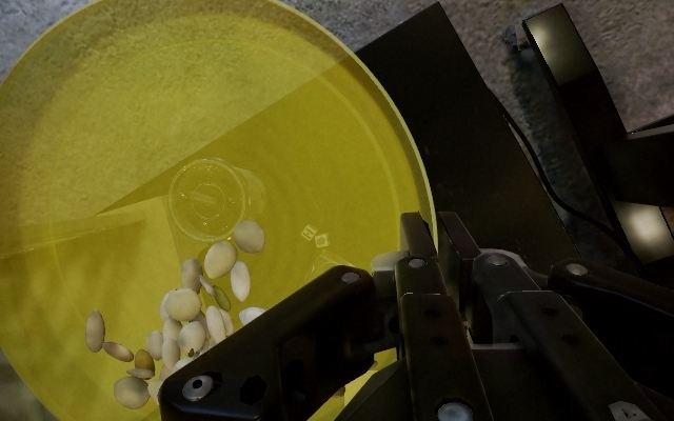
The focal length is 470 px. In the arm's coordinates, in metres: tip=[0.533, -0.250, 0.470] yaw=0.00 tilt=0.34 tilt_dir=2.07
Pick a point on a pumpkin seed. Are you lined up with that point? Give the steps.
Pumpkin seed: at (97, 334)
Where the gripper would land: (426, 189)
Offset right in the picture ≈ -0.139 m
Offset up in the picture ≈ -0.040 m
Picture right, in the arm's axes = (cos(yaw), sin(yaw)) = (cos(0.00), sin(0.00)) = (1.000, 0.000)
Picture up, in the arm's axes = (-sin(yaw), cos(yaw)) = (0.000, 1.000)
Move = offset right · picture right + offset up · picture up = -0.139 · (1.000, 0.000) + (-0.040) · (0.000, 1.000) = (-0.139, -0.040) m
Target = tip + move = (0.533, -0.250) + (-0.139, -0.040) = (0.394, -0.290) m
Distance to move = √((-0.139)² + (-0.040)²) = 0.145 m
Lined up (within 0.02 m)? 0.145 ≥ 0.02, so no
